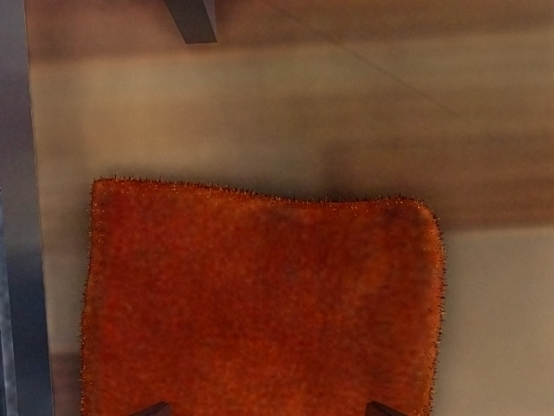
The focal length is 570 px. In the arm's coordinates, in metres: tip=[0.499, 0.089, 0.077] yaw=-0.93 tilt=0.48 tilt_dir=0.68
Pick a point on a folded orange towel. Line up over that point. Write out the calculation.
Folded orange towel: pixel (287, 338)
Going straight down, the gripper lands at: (269, 392)
Error right in the image ~ 0.006 m
Error up in the image ~ 0.018 m
Image right, in the arm's axes = (cos(yaw), sin(yaw)) = (cos(-0.93), sin(-0.93)) = (0.598, -0.802)
Image up, in the arm's axes = (-sin(yaw), cos(yaw)) = (0.802, 0.598)
Move = error right * image right + error up * image up = 0.006 * (0.598, -0.802) + 0.018 * (0.802, 0.598) = (0.018, 0.006) m
Target = tip + move = (0.499, 0.089) + (0.018, 0.006) = (0.517, 0.095) m
Length of the move = sqrt(0.018**2 + 0.006**2) = 0.019 m
Lined up to begin with (within 0.02 m)? 0.019 < 0.02, so yes
